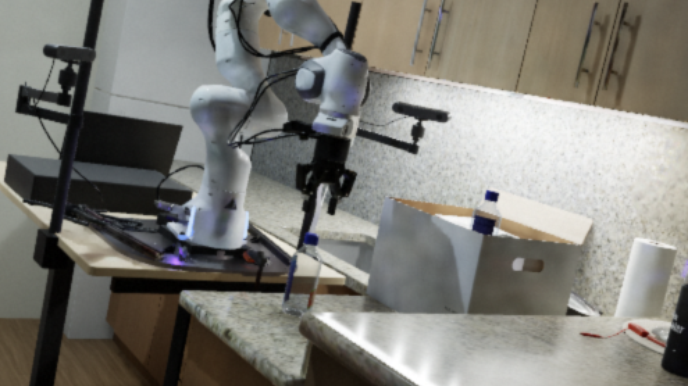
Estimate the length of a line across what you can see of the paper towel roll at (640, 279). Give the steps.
Actual size ≈ 10.4 cm
Endpoints: (625, 276), (667, 286)
Size in pixels = √((667 − 625)² + (286 − 276)²) = 43 px
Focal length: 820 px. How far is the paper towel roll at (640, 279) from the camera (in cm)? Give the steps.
Distance from the camera = focal length × actual size / size in pixels = 820 × 10.4 / 43 = 198.3 cm
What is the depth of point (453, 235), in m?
1.85
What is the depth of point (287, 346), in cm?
157.5
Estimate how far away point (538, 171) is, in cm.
262.6
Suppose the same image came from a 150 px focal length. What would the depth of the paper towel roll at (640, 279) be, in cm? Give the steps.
Distance from the camera = focal length × actual size / size in pixels = 150 × 10.4 / 43 = 36.3 cm
